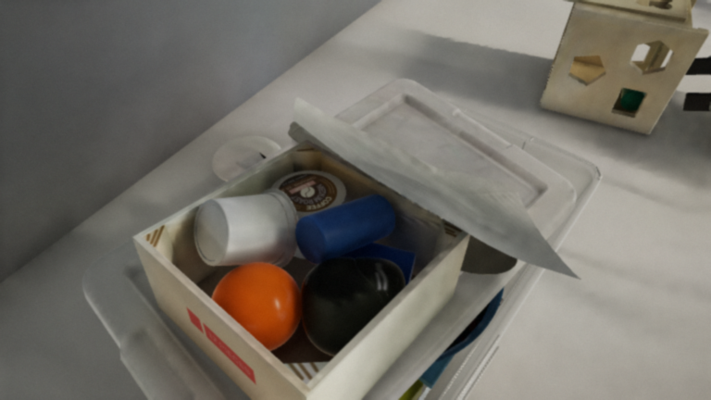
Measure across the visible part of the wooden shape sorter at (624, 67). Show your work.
Physical span ≈ 14.2 cm
Edges: (610, 124), (638, 14)
Span in pixels = sqrt((638 - 610)^2 + (124 - 14)^2) = 114 px
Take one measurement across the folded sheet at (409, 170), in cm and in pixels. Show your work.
Physical span ≈ 17.7 cm
Edges: (293, 112), (542, 236)
Span in pixels = sqrt((542 - 293)^2 + (236 - 112)^2) = 278 px
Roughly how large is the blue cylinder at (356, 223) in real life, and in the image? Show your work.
Physical span ≈ 6.3 cm
Edges: (297, 245), (393, 210)
Span in pixels = sqrt((393 - 297)^2 + (245 - 210)^2) = 102 px
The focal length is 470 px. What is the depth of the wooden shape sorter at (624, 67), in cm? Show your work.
Distance = focal length * physical span / span in pixels = 470 * 14.2 / 114 = 58.5 cm
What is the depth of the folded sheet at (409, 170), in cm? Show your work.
Distance = focal length * physical span / span in pixels = 470 * 17.7 / 278 = 29.9 cm
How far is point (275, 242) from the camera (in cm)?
27.2
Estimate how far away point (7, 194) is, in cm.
41.7
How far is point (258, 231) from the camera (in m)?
0.26
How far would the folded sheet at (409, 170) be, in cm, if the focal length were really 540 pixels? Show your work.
Distance = focal length * physical span / span in pixels = 540 * 17.7 / 278 = 34.4 cm
